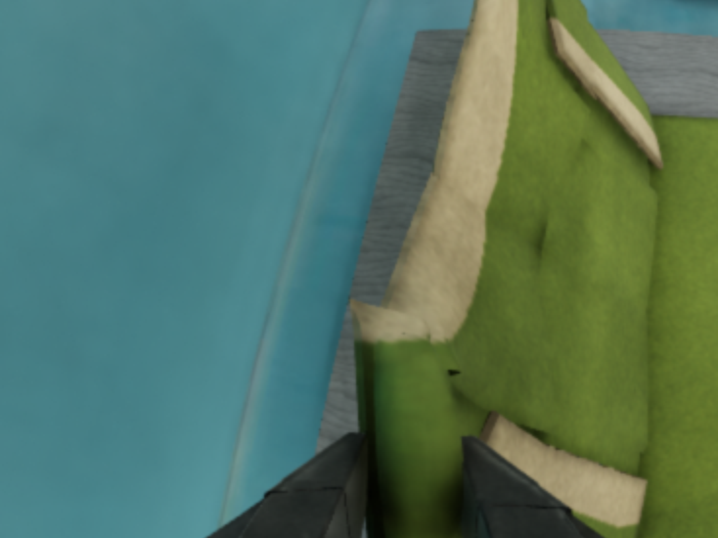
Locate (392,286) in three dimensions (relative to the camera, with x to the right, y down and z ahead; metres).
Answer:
(0.007, 0.004, 0.118)

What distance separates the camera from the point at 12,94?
22.1cm

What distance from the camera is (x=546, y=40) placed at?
0.569 ft

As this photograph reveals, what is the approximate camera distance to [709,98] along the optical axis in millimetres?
251

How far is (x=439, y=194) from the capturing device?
15.1 cm

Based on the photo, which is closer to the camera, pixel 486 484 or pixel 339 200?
pixel 486 484

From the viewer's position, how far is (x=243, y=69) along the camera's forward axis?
1.305ft

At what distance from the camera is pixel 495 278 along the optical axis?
0.515ft

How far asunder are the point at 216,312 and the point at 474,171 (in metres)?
0.278

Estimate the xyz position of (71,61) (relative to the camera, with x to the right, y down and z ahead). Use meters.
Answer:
(-0.166, -0.112, 0.251)

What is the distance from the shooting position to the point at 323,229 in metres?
0.435

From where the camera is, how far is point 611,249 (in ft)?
0.670

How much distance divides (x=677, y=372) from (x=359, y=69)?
41.2 cm

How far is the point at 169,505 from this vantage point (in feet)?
1.112

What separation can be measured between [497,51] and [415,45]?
209 millimetres

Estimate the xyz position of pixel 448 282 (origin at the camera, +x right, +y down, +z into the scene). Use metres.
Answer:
(0.023, 0.004, 0.136)

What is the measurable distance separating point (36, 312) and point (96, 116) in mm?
116

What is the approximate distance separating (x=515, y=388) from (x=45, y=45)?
0.914 feet

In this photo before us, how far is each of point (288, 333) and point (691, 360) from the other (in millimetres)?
291
